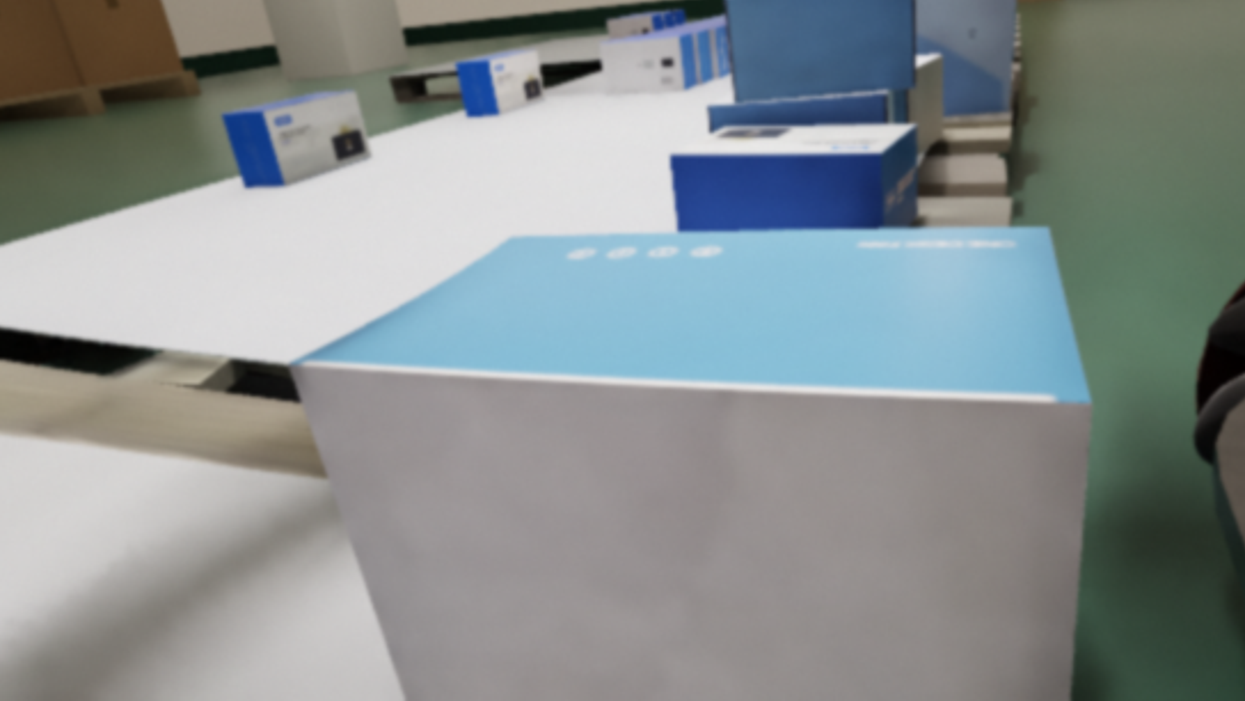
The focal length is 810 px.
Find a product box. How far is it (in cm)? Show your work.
Pixel: (287, 138)
Endpoints: (233, 155), (363, 122)
Span in the image = √((363 - 233)² + (155 - 122)²) = 134 px
Physical span ≈ 17.4 cm
Distance = focal length · physical span / span in the image = 810 · 17.4 / 134 = 105.2 cm
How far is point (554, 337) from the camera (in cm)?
17.0
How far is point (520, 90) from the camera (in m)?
1.50
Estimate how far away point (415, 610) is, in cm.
18.9
